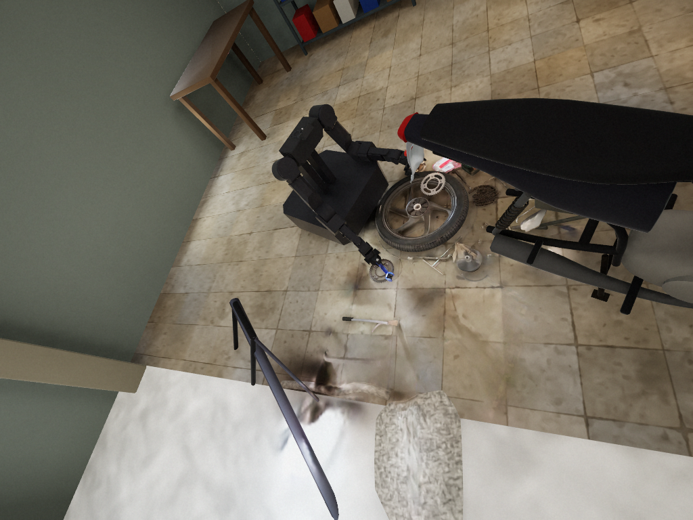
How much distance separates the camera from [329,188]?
219.0cm

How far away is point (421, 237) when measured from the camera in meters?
1.889

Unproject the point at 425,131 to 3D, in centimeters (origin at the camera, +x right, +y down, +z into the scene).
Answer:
(30.1, -48.9, 119.0)

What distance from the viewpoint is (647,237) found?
110.7cm

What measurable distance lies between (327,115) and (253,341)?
52.80 inches

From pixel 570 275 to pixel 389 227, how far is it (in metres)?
1.044

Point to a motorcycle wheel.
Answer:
(431, 240)

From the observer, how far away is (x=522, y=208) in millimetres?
1160

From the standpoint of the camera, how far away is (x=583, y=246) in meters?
1.222

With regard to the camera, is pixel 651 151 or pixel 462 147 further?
pixel 462 147

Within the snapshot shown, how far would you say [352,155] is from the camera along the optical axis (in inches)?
82.01

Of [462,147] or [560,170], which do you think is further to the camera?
[462,147]

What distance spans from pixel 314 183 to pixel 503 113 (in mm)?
1275

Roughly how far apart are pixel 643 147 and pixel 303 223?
178.2 centimetres

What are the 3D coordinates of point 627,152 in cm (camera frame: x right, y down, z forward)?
(76.2, -29.3, 84.8)

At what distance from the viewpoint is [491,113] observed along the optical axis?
1.074 meters

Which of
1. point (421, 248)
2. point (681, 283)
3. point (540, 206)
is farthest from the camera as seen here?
point (421, 248)

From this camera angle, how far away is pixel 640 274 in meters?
1.152
